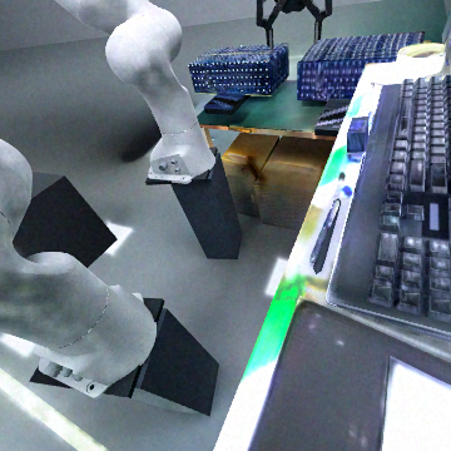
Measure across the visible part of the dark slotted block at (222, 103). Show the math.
Real size ≈ 15.3 cm
Opposite edges: (206, 103), (243, 103)
Apparent size = 243 - 206 = 37 px
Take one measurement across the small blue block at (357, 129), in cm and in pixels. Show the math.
Real size ≈ 5.0 cm
Opposite edges: (356, 152), (359, 116)
Apparent size = √((359 - 356)² + (152 - 116)²) = 36 px
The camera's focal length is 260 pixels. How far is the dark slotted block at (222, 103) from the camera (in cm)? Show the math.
Distance = focal length · real size / apparent size = 260 · 15.3 / 37 = 107.5 cm
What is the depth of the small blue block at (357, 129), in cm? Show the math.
Distance = focal length · real size / apparent size = 260 · 5.0 / 36 = 36.1 cm
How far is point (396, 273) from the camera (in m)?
0.226
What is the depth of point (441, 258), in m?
0.218
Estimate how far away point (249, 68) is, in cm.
100.0
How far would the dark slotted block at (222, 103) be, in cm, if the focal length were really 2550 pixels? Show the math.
Distance = focal length · real size / apparent size = 2550 · 15.3 / 37 = 1054.5 cm
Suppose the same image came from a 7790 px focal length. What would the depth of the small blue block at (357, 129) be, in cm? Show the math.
Distance = focal length · real size / apparent size = 7790 · 5.0 / 36 = 1081.9 cm
